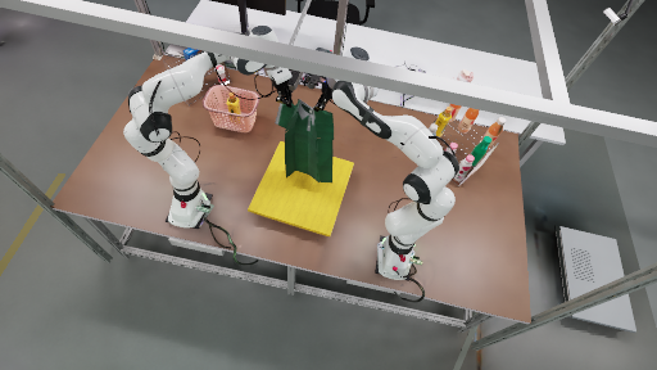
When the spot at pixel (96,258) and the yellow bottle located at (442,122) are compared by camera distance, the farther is the spot at pixel (96,258).
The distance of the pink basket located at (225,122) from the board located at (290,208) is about 0.67 m.
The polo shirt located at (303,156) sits 1.86 m from the camera.
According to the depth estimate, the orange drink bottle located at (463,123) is 2.04 m from the camera.
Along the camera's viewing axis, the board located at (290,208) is 1.86 m out.
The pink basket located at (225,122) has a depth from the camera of 2.12 m.
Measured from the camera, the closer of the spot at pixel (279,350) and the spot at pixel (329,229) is the spot at pixel (329,229).
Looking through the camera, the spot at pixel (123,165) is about 1.99 m away.
